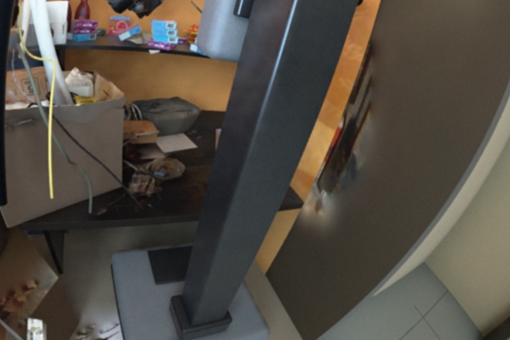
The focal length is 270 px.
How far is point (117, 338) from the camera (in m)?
0.79
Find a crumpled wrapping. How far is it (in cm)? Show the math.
Position in the image: (159, 165)
Edges: (147, 171), (183, 165)
Apparent size = sqrt((183 - 147)^2 + (171 - 165)^2) = 36 px
True size ≈ 12.6 cm
Distance = focal length * true size / apparent size = 270 * 12.6 / 36 = 94.5 cm
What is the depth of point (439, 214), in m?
0.52
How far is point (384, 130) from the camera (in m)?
0.65
